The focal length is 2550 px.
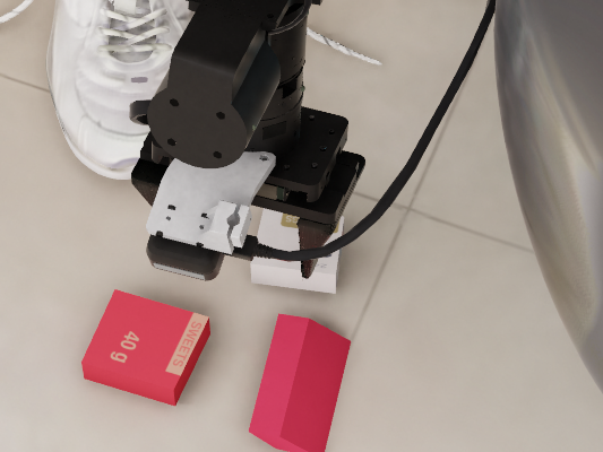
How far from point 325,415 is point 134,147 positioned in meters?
0.21

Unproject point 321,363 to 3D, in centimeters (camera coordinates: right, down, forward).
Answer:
(1.3, 8.5, 157.8)

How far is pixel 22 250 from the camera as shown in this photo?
1.63m

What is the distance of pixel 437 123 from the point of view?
1.45 meters

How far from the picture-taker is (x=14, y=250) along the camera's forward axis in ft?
5.35

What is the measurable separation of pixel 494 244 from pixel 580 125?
29.9 centimetres

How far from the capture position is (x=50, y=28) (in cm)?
172.1

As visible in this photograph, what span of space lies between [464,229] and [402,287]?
5.9cm

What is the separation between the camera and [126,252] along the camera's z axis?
1630 millimetres

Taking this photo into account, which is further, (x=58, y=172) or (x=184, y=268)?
(x=58, y=172)

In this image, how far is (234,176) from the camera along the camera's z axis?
1438mm

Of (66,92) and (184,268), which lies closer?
(184,268)

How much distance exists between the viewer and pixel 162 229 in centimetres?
142.7

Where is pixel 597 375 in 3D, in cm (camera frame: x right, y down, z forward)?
(16.6, 8.4, 142.4)

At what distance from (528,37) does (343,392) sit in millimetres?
321

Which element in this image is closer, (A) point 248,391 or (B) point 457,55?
(A) point 248,391

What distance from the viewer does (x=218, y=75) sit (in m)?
1.33
